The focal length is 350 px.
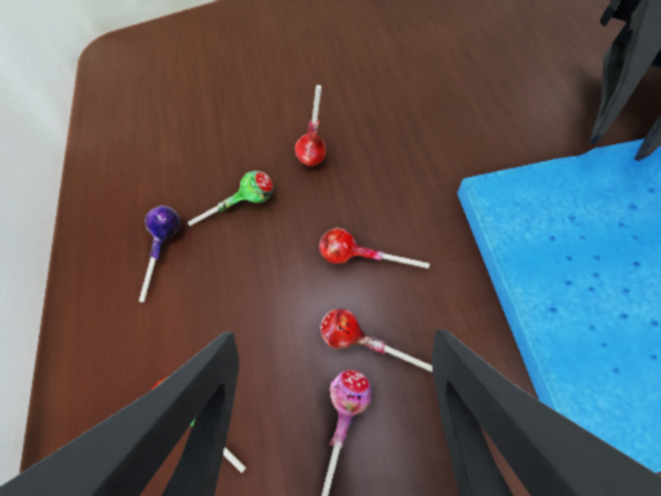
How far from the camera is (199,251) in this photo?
0.292 meters

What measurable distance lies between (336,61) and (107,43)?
0.285 metres

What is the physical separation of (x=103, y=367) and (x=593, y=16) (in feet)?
1.721

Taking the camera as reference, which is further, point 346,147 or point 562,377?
point 346,147

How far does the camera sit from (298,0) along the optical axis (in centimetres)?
40.5

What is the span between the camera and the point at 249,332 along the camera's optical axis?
25.9 cm

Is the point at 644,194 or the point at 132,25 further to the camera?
the point at 132,25

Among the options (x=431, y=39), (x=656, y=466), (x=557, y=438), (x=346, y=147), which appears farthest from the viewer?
(x=431, y=39)

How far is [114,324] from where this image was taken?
27.6 centimetres

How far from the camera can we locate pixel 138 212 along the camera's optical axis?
0.316m

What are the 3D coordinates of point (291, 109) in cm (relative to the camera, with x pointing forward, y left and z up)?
(34.0, 3.8, 13.4)

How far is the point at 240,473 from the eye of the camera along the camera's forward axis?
22.4 cm

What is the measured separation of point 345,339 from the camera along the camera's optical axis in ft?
0.742

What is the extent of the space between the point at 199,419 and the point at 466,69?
357 mm

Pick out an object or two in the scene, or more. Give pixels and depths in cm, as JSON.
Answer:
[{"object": "purple lollipop", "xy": [163, 225], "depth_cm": 28.1}, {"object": "red lollipop", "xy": [311, 145], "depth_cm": 28.7}, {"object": "pink lollipop", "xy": [356, 395], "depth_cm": 20.9}, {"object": "green lollipop", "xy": [252, 190], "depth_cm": 28.1}]

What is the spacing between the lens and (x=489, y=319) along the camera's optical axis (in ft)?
0.787

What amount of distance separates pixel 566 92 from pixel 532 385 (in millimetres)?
248

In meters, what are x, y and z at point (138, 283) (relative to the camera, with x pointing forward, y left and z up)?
(0.287, 0.156, -0.029)
